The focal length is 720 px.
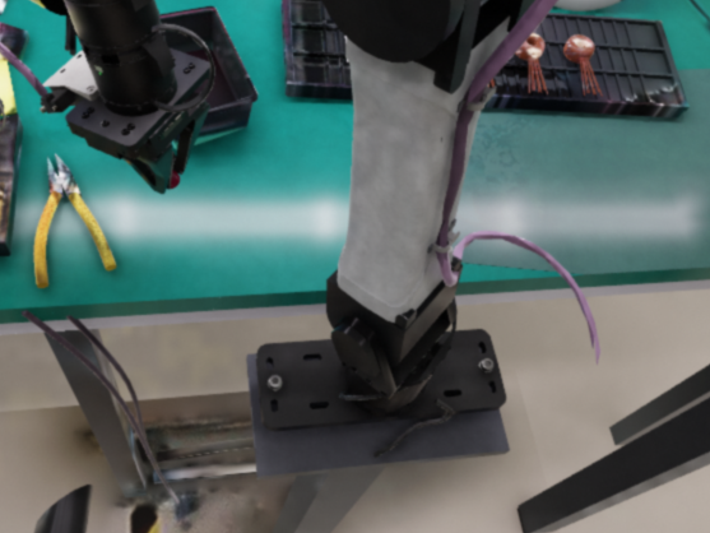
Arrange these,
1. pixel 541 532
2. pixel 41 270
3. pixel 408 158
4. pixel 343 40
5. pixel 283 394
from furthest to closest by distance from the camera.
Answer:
1. pixel 541 532
2. pixel 343 40
3. pixel 41 270
4. pixel 283 394
5. pixel 408 158

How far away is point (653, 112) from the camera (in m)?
0.845

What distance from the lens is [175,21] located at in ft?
2.433

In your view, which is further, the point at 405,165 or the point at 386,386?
the point at 386,386

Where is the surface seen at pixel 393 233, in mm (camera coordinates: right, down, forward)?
(21, -18, 396)

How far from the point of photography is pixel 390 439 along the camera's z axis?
589mm

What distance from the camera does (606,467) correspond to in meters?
1.100

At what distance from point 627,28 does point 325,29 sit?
14.83 inches

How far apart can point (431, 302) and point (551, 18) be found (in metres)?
0.571

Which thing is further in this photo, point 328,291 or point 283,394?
point 283,394

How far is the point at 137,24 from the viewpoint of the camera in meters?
0.466

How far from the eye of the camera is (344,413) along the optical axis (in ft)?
1.837

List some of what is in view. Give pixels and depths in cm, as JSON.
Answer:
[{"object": "copper coil", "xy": [533, 47], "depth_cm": 81.9}, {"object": "yellow-handled pliers", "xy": [73, 195], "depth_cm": 65.7}]

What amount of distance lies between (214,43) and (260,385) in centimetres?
40.4

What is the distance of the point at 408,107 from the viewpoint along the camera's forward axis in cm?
31.7

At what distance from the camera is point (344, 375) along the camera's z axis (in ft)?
1.889

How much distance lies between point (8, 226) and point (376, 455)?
0.376 m

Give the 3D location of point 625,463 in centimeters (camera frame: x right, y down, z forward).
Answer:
(38.9, 28.4, 105.1)
